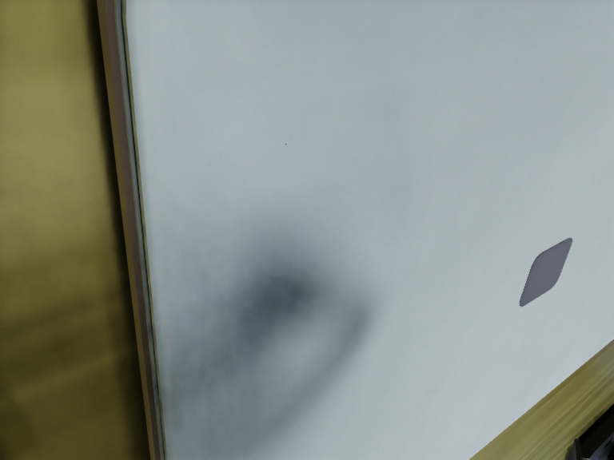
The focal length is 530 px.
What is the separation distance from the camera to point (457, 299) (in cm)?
16.2

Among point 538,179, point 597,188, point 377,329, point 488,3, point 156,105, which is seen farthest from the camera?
point 597,188

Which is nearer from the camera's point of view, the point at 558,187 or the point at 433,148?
the point at 433,148

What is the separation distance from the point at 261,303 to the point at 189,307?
1.6cm

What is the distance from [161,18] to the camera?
0.070 m

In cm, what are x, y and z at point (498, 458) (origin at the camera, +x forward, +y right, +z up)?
(32.0, 11.5, -13.7)

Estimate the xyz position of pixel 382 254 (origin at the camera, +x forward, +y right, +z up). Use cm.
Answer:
(12.6, 1.8, -0.6)

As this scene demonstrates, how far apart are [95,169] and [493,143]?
0.095 metres

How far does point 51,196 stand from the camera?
8.7cm

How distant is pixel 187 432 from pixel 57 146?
0.205 ft

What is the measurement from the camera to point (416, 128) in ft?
0.370

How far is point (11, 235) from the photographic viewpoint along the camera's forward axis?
85 millimetres

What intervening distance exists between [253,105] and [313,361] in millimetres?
67

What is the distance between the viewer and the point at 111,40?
0.073 m

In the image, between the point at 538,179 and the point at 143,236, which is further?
the point at 538,179

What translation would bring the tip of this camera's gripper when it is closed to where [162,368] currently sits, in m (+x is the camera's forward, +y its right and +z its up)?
(0.004, -0.026, 0.021)

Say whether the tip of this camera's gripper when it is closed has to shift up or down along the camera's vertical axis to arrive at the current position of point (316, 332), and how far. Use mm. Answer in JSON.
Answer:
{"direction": "up", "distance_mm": 23}

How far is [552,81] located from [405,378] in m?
0.094

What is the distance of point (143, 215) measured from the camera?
0.083 meters

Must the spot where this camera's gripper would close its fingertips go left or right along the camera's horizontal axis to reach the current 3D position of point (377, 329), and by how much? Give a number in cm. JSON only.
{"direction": "right", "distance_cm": 2.0}

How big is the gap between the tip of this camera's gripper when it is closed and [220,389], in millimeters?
26

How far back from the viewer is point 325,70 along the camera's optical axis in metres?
0.090

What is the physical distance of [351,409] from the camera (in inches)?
5.91

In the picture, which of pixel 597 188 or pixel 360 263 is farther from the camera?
pixel 597 188

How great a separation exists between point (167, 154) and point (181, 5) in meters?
0.021

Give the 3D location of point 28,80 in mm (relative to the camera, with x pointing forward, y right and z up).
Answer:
(77, -40, 22)

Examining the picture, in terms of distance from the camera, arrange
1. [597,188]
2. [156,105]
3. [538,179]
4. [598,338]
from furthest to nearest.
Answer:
1. [598,338]
2. [597,188]
3. [538,179]
4. [156,105]
